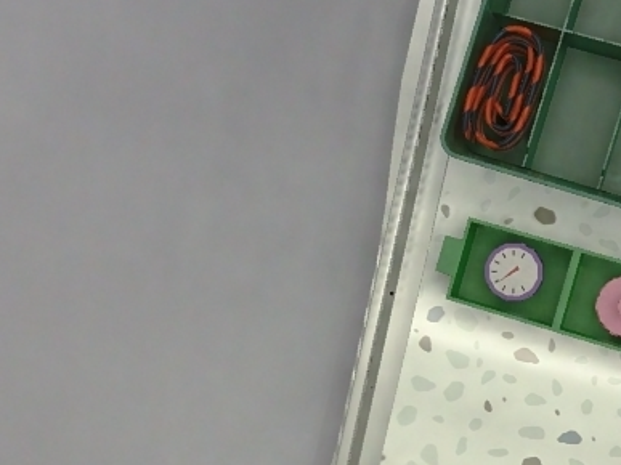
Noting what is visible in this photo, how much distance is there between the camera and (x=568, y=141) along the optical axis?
0.98 meters

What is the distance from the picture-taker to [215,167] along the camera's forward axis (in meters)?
0.67

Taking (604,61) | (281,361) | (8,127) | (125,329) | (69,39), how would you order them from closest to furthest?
1. (8,127)
2. (69,39)
3. (125,329)
4. (281,361)
5. (604,61)

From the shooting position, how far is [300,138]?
80.6 cm

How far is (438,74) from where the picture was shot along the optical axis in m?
1.04

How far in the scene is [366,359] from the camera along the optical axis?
3.419ft

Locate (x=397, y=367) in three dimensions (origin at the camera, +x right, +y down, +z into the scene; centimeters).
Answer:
(7.4, 11.6, 103.5)

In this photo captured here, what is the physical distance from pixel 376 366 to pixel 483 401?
102 mm

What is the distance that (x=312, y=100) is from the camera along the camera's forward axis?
815mm

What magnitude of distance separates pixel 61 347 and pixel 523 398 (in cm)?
53.4

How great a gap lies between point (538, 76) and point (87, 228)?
19.06 inches

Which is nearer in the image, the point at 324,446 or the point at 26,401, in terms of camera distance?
the point at 26,401

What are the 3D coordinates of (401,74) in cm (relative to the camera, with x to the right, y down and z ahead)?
(7.9, -13.7, 104.9)

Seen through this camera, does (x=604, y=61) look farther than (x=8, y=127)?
Yes

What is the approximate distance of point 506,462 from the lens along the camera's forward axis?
0.99 meters

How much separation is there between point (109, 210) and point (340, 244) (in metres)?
0.40

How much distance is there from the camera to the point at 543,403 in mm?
983
